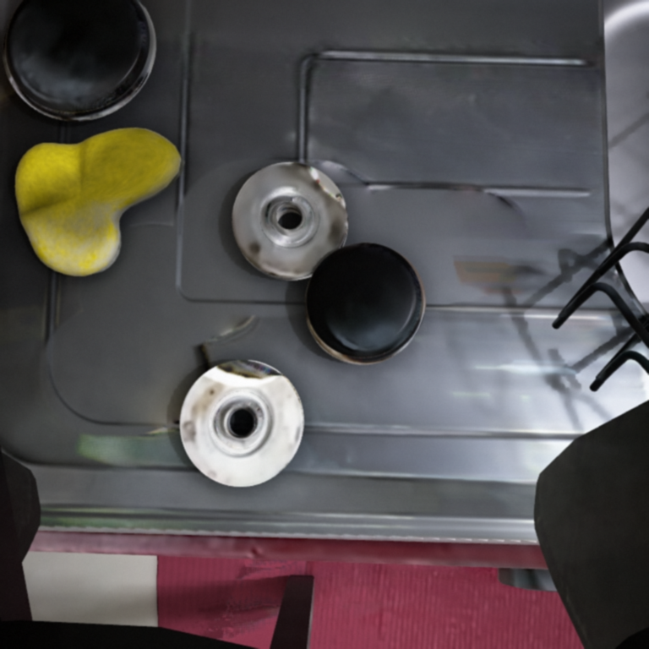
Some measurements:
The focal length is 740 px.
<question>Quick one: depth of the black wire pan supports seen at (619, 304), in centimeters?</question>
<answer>36.5</answer>
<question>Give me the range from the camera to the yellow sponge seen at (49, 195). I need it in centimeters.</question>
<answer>43.2</answer>
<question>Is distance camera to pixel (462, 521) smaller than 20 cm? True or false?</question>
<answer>false</answer>
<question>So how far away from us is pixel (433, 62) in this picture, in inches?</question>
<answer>18.0</answer>
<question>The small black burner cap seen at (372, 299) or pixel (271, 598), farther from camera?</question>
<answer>pixel (271, 598)</answer>
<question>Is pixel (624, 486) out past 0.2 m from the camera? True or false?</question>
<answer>false</answer>
